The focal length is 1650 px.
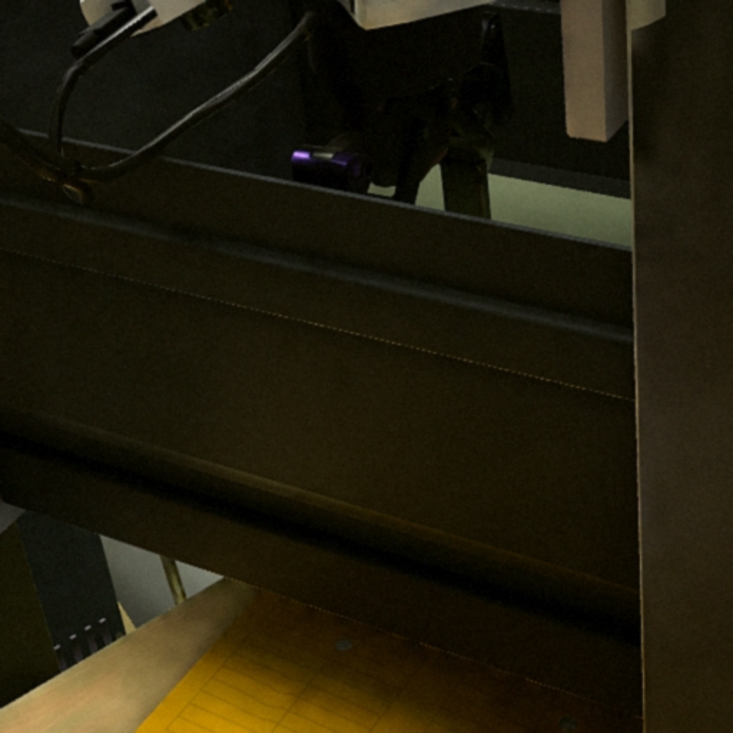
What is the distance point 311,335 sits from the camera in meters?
0.682

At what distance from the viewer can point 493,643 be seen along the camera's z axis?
2.358ft

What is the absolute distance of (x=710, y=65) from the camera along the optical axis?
0.477m

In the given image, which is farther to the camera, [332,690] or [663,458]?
[332,690]

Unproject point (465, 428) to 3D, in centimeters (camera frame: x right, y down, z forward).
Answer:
(4.0, 2.5, 66.4)

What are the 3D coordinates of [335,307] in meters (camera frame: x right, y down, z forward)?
(-0.012, -0.024, 0.655)

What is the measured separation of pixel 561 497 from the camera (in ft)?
2.157

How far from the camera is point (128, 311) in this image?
28.95 inches

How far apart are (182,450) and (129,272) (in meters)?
0.101

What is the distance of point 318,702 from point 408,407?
186mm

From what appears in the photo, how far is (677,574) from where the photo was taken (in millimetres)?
598

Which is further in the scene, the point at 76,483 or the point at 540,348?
the point at 76,483

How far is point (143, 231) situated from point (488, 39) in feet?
0.588

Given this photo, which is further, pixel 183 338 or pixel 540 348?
pixel 183 338

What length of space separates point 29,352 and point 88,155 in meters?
0.138

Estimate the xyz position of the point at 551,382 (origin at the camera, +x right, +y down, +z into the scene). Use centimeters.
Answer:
(7.0, 0.6, 62.6)

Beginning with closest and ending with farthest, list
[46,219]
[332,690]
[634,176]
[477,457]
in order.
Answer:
1. [634,176]
2. [477,457]
3. [46,219]
4. [332,690]

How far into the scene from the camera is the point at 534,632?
2.297 ft

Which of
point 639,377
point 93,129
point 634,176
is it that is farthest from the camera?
point 93,129

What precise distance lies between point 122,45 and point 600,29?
1.420 feet

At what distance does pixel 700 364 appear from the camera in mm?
539

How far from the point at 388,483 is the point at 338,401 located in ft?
0.141

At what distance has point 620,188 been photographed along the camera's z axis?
94.0 centimetres
